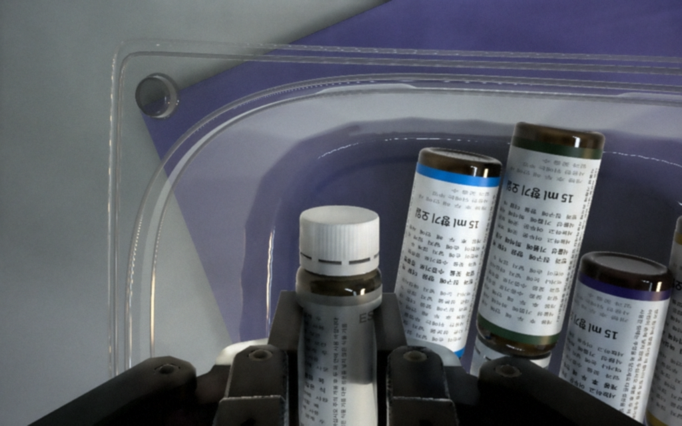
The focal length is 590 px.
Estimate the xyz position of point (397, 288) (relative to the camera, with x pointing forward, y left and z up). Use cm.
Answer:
(17.5, -1.7, -2.2)

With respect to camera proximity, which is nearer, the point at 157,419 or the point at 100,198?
the point at 157,419

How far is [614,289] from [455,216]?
0.04 meters

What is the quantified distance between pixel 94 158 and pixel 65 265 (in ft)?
0.15

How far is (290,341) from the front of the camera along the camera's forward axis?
0.458 ft

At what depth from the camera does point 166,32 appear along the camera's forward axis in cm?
20.0

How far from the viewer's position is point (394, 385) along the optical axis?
0.12 m

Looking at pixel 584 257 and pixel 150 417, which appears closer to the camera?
pixel 150 417

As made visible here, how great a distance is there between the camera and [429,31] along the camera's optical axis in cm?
17.7

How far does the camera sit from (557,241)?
15.6cm

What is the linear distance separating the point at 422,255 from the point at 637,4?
9.1 centimetres

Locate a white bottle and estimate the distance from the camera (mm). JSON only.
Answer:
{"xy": [443, 211], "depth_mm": 161}

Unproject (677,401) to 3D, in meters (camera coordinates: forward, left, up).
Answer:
(0.159, -0.090, -0.051)

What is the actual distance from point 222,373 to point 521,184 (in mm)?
90

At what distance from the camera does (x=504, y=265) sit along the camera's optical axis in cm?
16.2

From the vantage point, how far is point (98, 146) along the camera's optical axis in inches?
8.46

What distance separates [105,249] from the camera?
0.22 metres

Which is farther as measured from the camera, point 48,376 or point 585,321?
point 48,376
